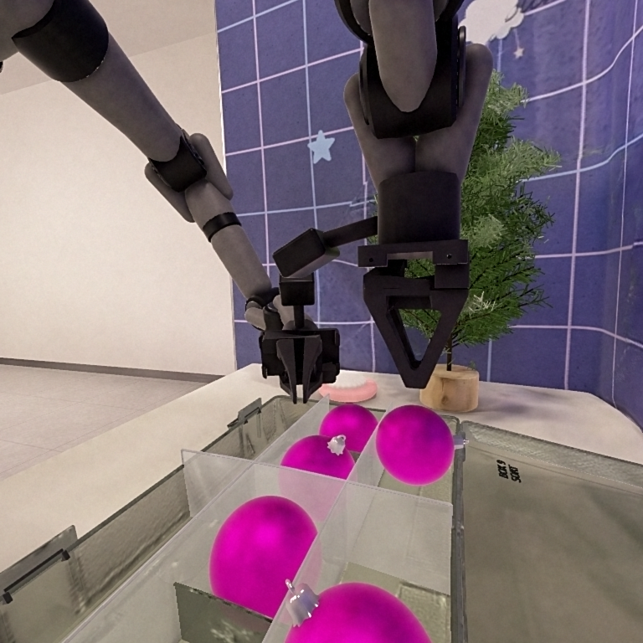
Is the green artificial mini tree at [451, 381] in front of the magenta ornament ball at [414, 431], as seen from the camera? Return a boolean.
False
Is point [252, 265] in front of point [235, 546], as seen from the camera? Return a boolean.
False
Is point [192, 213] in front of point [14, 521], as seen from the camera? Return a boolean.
False
